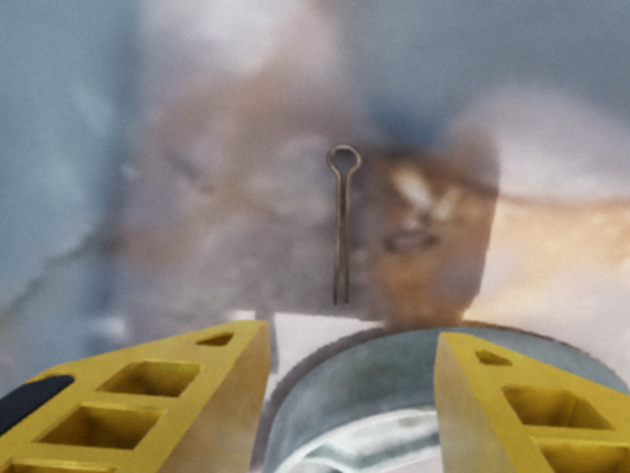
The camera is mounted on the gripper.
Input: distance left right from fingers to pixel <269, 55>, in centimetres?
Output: Best guess: 1.9 centimetres left.
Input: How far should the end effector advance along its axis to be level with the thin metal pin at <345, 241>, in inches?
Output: Approx. 1.2 inches.
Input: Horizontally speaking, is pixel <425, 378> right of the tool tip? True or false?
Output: True.
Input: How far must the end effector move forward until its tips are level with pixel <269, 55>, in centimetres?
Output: About 3.3 centimetres along the axis.
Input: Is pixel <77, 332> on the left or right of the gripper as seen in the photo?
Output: Left for pixel <77, 332>.
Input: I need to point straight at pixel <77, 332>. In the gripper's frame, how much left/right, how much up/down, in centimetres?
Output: Shift 8.4 centimetres left and 3.3 centimetres down.
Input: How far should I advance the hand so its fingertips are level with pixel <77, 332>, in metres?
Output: Looks like 0.034 metres.
